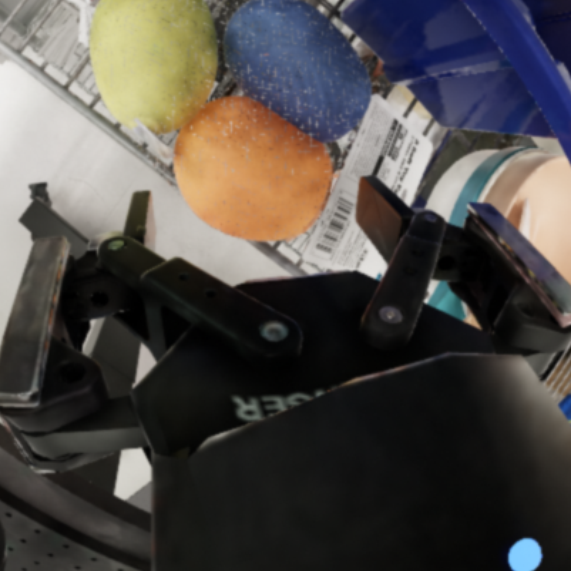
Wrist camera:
Would the surface at <469, 459> be more than 3.5 inches from the camera in this shot?
Answer: No
Estimate depth: the surface at <528, 32>. Answer in inches.
Answer: 4.1
Looking at this photo, is the surface at <554, 118> farther from the camera than the surface at <51, 432>?
Answer: Yes
What distance separates the surface at <425, 57> from the camera? Answer in inches.
Answer: 7.0
depth of the surface at <299, 194>
Answer in inches.
Answer: 7.3
Under 60 inches from the camera, the surface at <90, 214>?
Answer: Yes
Tell me the distance between the surface at <554, 118> and the surface at <528, 32>. Answer in inches.
Answer: 1.6
Could you tell me how far apart the surface at <425, 57> and the surface at <299, 194> really are? Answer in inches.
Answer: 3.9
